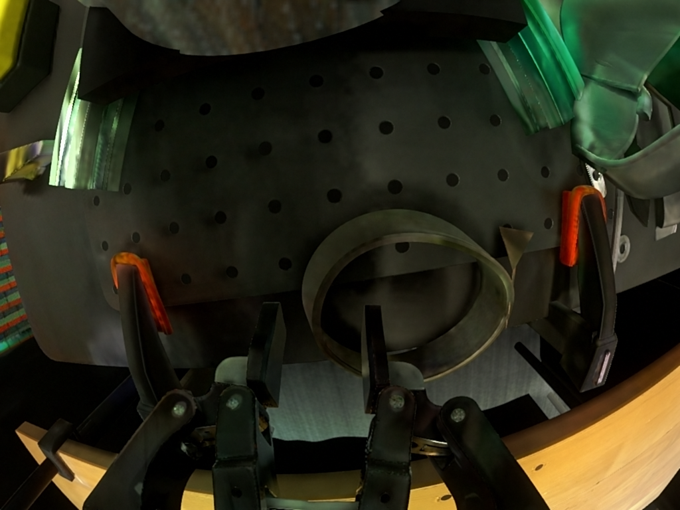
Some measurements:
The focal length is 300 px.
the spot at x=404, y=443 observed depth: 6.9 centimetres.
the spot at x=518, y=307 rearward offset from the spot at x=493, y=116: 3.3 centimetres.
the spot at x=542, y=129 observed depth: 11.3 centimetres.
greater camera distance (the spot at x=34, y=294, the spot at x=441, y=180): The spot at x=34, y=294.
